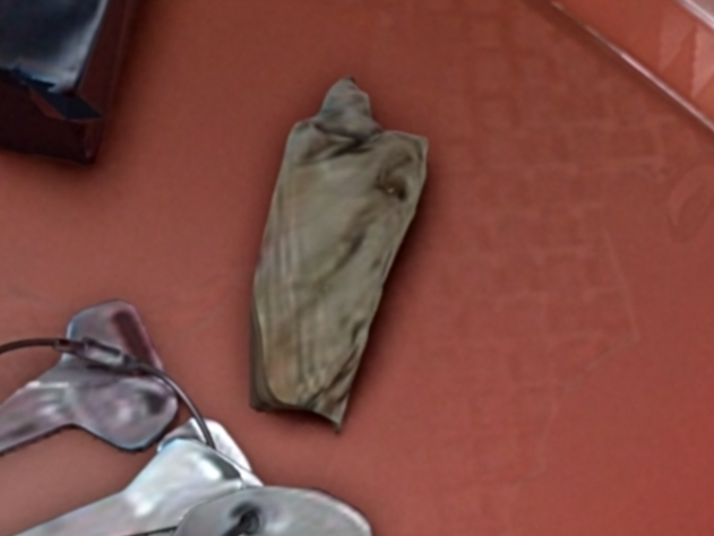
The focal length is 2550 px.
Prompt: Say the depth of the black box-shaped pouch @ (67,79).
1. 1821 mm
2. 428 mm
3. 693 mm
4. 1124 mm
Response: 2

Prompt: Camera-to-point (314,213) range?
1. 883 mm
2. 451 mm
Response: 2

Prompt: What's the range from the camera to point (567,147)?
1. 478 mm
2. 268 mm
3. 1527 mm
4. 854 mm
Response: 1

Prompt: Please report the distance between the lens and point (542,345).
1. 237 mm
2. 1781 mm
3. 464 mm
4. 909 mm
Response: 3

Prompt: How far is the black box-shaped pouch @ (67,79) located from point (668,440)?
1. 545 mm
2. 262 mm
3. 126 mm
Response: 3

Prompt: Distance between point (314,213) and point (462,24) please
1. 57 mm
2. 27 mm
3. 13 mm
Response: 1

